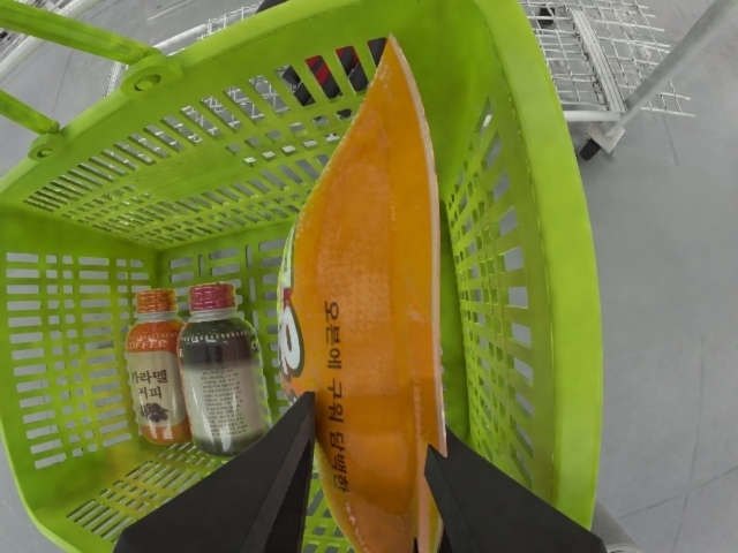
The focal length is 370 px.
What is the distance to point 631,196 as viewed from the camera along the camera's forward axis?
1.382ft

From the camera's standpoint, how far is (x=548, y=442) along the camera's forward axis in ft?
0.270

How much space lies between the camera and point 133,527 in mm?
38

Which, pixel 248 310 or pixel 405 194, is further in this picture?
pixel 248 310

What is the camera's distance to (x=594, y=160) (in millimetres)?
432

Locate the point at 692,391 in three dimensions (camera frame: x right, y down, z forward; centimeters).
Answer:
(49.6, 17.6, 38.6)

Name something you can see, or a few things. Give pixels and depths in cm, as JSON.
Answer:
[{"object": "orange snack bag", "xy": [352, 292], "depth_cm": 9.7}, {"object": "green basket", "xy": [447, 45], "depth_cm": 11.2}, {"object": "snack rack", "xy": [703, 32], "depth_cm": 15.6}, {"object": "red topped container", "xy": [231, 386], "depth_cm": 23.6}]

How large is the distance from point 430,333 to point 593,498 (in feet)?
0.227

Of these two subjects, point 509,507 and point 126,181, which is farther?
point 126,181

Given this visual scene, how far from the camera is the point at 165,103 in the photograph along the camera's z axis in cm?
12.5

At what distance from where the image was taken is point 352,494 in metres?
0.092

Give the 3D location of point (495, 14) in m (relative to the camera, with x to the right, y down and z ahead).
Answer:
(0.037, -0.076, 0.083)

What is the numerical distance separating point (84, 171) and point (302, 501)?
0.202m

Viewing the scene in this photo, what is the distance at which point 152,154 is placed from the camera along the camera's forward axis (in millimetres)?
160

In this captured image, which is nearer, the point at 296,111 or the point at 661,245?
the point at 296,111

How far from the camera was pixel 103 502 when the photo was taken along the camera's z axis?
0.182 m

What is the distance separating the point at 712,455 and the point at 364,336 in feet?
2.300

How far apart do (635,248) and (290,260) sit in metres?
0.497
